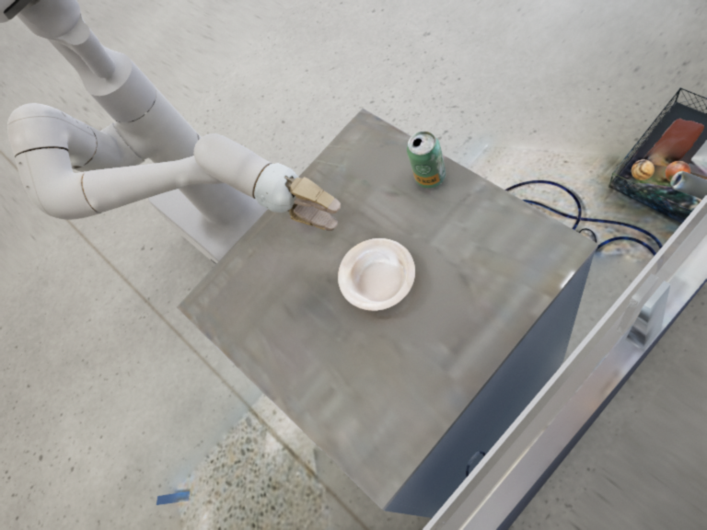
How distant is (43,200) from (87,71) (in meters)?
0.409

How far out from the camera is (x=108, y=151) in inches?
57.18

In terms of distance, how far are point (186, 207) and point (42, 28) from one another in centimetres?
92.9

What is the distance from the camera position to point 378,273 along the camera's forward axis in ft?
3.738

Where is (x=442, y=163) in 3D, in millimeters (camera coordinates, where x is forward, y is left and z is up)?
(1140, -178, 204)

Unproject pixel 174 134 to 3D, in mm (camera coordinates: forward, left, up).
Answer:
(1581, 498, 362)

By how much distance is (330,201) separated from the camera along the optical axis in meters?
1.099

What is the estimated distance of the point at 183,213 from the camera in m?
2.083

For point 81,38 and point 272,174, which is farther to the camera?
point 81,38

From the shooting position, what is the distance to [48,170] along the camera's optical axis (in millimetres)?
1153

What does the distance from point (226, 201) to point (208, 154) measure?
2.529ft

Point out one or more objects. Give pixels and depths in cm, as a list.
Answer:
- reddish-brown slab (672, 145): 197.2 cm
- green soda can (419, 145): 110.1 cm
- bowl (364, 275): 114.6 cm

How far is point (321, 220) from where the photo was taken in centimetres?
114.5

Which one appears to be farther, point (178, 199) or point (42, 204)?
point (178, 199)

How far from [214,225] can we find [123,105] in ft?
2.056

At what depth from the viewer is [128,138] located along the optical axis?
60.46 inches

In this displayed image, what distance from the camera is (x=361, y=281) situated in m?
1.141

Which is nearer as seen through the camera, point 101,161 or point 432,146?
point 432,146
